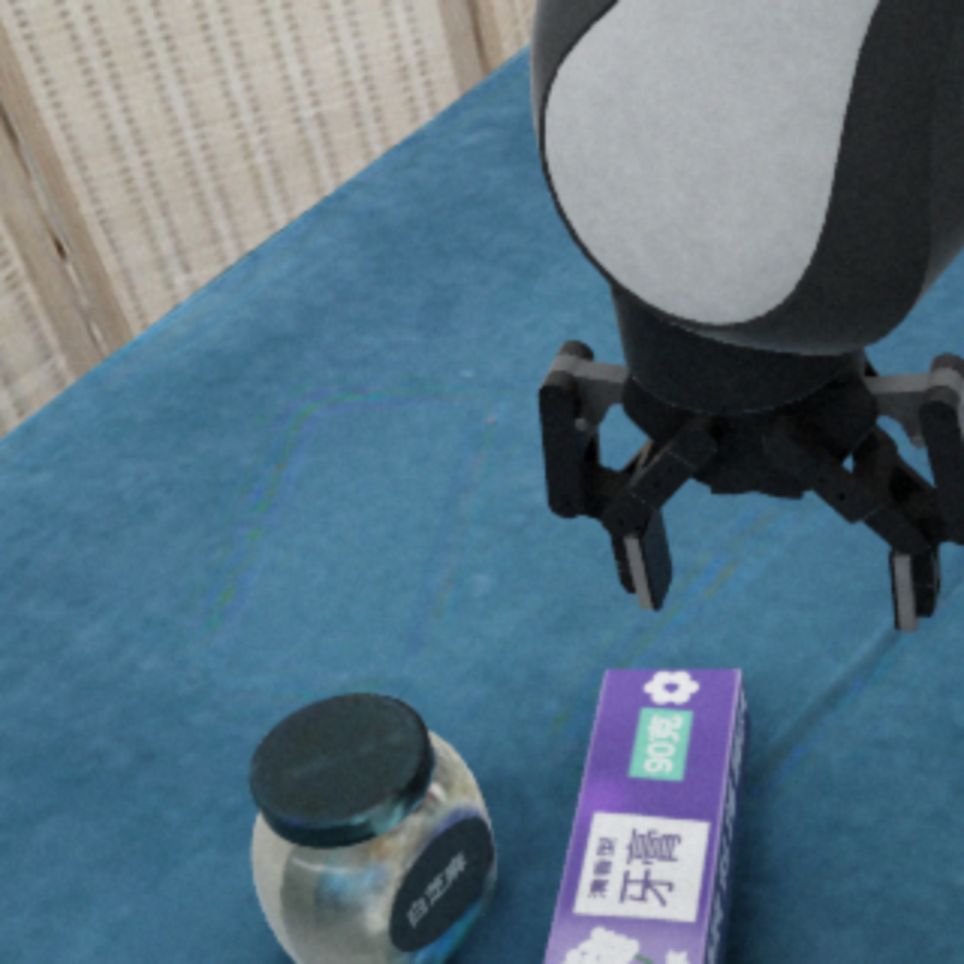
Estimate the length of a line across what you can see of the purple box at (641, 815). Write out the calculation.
Real span: about 6.9 cm
Edge pixels: (575, 808), (741, 827)
Span in pixels = sqrt((741 - 575)^2 + (827 - 808)^2) = 167 px
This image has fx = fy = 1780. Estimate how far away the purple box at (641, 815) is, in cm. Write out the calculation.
Depth = focal length * real span / span in pixels = 1780 * 6.9 / 167 = 73.5 cm
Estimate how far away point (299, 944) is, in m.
0.67
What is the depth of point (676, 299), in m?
0.36
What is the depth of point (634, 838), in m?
0.68
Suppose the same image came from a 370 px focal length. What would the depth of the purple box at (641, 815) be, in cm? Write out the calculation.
Depth = focal length * real span / span in pixels = 370 * 6.9 / 167 = 15.3 cm
